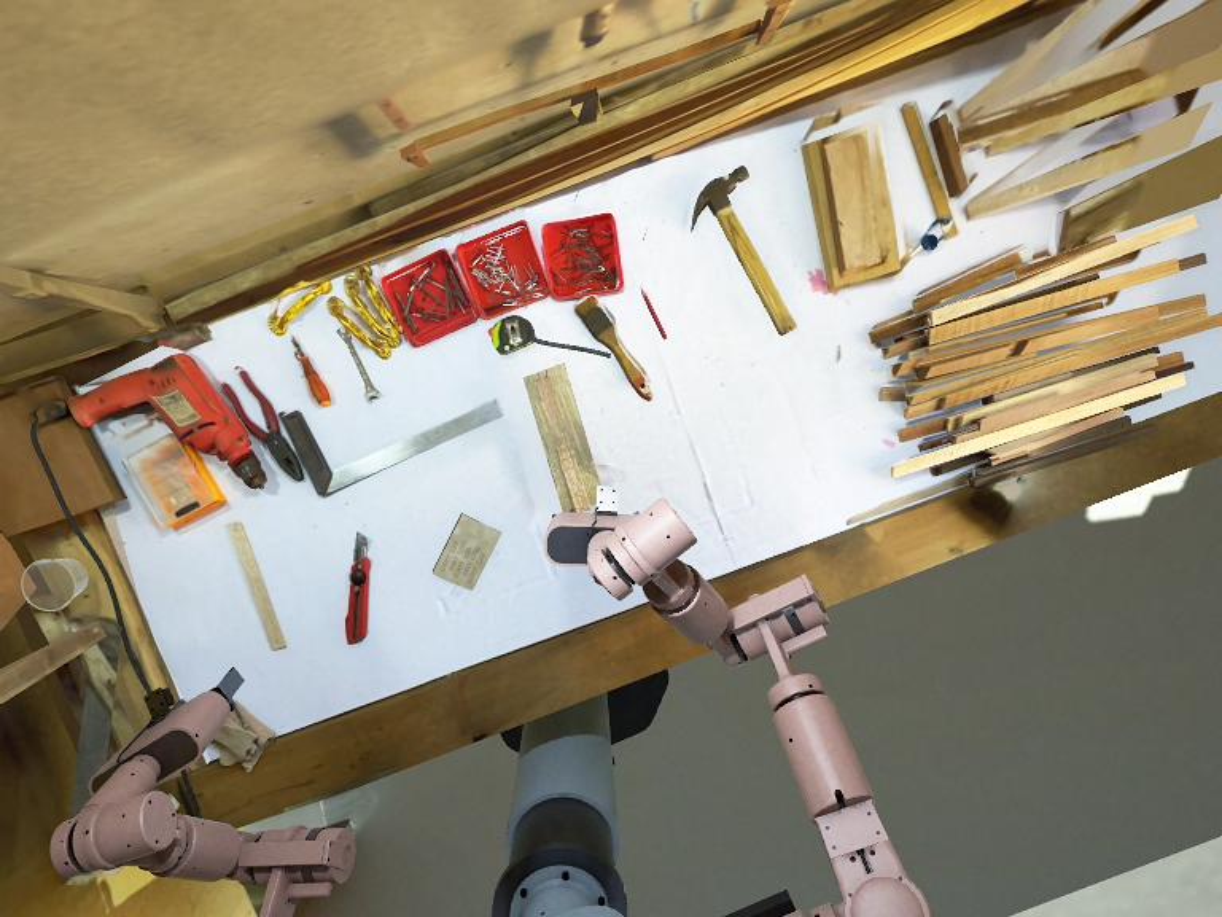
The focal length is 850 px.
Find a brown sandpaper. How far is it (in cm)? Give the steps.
Location: (471, 537)
Endpoints: (451, 582), (481, 522)
Apparent size = sqrt((481 - 451)**2 + (582 - 522)**2) = 67 px
Physical size ~ 10.4 cm
Depth = focal length * physical size / apparent size = 850 * 10.4 / 67 = 131.9 cm
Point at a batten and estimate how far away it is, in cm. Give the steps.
Location: (1138, 366)
Endpoints: (945, 425), (1156, 358)
Apparent size = sqrt((1156 - 945)**2 + (425 - 358)**2) = 221 px
Physical size ~ 34.3 cm
Depth = focal length * physical size / apparent size = 850 * 34.3 / 221 = 131.9 cm
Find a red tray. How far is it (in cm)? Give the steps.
Location: (439, 271)
Endpoints: (412, 262), (445, 335)
Apparent size = sqrt((445 - 412)**2 + (335 - 262)**2) = 80 px
Physical size ~ 11.7 cm
Depth = focal length * physical size / apparent size = 850 * 11.7 / 80 = 124.3 cm
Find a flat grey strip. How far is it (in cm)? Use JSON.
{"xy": [338, 479], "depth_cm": 130.5}
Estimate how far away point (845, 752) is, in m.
0.927
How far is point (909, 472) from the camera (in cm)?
131.7
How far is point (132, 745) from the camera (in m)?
1.050
